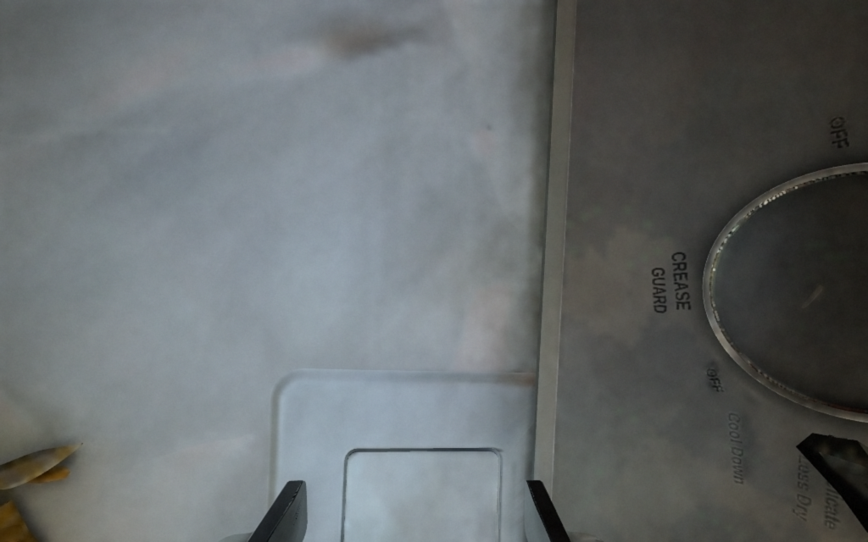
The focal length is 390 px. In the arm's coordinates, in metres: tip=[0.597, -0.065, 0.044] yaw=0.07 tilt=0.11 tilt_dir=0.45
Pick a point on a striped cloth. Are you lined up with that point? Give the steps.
Striped cloth: pixel (30, 466)
Going straight down, the gripper lands at: (411, 440)
Gap right in the image ≈ -0.181 m
Gap up in the image ≈ 0.001 m
Image right, in the arm's axes = (cos(yaw), sin(yaw)) = (cos(0.07), sin(0.07)) = (0.998, 0.070)
Image up, in the arm's axes = (-sin(yaw), cos(yaw)) = (-0.070, 0.998)
Move = gap right × image right + gap up × image up = -0.181 × (0.998, 0.070) + 0.001 × (-0.070, 0.998) = (-0.181, -0.012) m
Goal = tip + move = (0.597, -0.065) + (-0.181, -0.012) = (0.416, -0.077) m
Distance to move = √((-0.181)² + (-0.012)²) = 0.181 m
Lined up (within 0.02 m)? 0.181 ≥ 0.02, so no
